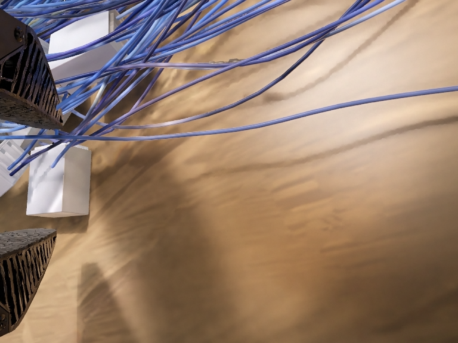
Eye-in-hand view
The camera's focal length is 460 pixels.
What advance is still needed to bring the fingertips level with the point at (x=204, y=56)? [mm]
6 mm
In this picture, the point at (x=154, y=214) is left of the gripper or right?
Right
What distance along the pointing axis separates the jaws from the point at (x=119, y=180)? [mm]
18 mm
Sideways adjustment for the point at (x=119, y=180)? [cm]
Right: 2.4 cm
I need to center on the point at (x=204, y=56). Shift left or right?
Right
